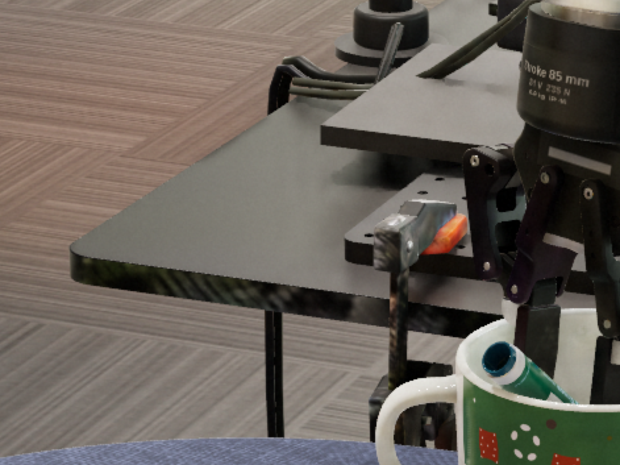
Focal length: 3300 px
Q1. The surface at (556, 253) — depth (m)? Just the number.
A1. 1.45

Q2. How far are the surface at (586, 415) and the surface at (556, 253) from each other (m)? Just the number.
A2. 0.09

Q3. Say how far the surface at (161, 216) is from the surface at (554, 361). Measure in m. Just the number.
A3. 0.37

Q4. Where along the depth axis is the surface at (161, 216), counting from the camera (m)? Just the number.
A4. 1.79

Q5. Range to the surface at (554, 361) (m)? Just the number.
A5. 1.48

Q6. Could you estimate how far the surface at (571, 289) is from the camera (m)? Just the number.
A6. 1.67

